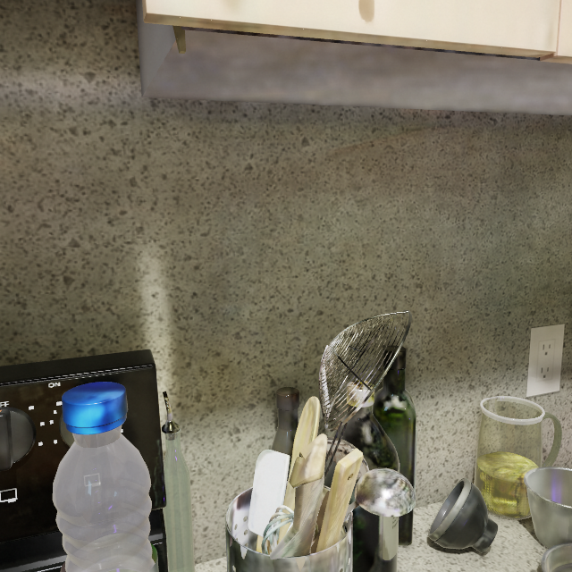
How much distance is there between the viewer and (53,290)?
1.917 ft

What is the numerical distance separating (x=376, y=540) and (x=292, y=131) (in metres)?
0.497

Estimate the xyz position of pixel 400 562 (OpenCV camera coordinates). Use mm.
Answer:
(151, 364, 698)

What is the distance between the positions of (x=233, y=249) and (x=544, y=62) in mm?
375

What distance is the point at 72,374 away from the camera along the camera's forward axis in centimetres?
50.2

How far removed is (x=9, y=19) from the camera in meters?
0.529

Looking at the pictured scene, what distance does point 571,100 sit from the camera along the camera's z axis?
65.0 cm

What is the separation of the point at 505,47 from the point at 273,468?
1.387ft

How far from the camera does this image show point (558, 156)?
2.625 feet

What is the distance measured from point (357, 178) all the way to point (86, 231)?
0.341 metres

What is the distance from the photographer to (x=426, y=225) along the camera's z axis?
2.425 ft

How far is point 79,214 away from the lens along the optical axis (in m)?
0.581

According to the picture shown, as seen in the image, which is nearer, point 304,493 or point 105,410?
point 304,493

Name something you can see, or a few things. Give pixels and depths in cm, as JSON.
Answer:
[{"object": "clear plastic bottle", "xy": [92, 504], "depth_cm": 38.8}, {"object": "glass container", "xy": [499, 446], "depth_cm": 77.0}, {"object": "metal utensil", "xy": [337, 428], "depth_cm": 53.8}, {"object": "wooden spatula", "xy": [346, 480], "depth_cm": 41.0}, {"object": "steel ladle", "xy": [391, 487], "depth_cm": 48.6}]

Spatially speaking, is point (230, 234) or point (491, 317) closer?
point (230, 234)

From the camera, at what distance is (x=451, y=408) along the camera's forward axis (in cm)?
80.8

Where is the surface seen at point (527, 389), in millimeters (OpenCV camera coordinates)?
(390, 167, 856)
